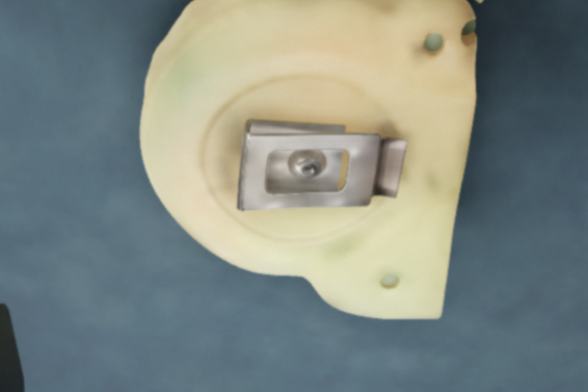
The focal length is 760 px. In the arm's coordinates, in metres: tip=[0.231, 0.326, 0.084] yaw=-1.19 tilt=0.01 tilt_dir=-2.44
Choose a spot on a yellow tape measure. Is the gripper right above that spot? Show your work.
Yellow tape measure: pixel (321, 74)
Where the gripper would land: (296, 176)
Error right in the picture ≈ 0.004 m
Error up in the picture ≈ 0.020 m
Picture right, in the arm's axes = (cos(yaw), sin(yaw)) = (cos(-1.19), sin(-1.19)) = (0.372, -0.928)
Picture up, in the arm's axes = (-sin(yaw), cos(yaw)) = (0.928, 0.372)
Move = error right * picture right + error up * picture up = 0.004 * (0.372, -0.928) + 0.020 * (0.928, 0.372) = (0.020, 0.004) m
Target = tip + move = (0.231, 0.326) + (0.020, 0.004) = (0.251, 0.330) m
Distance to move = sqrt(0.020^2 + 0.004^2) = 0.02040 m
Lined up (within 0.02 m)? 0.02040 >= 0.02, so no
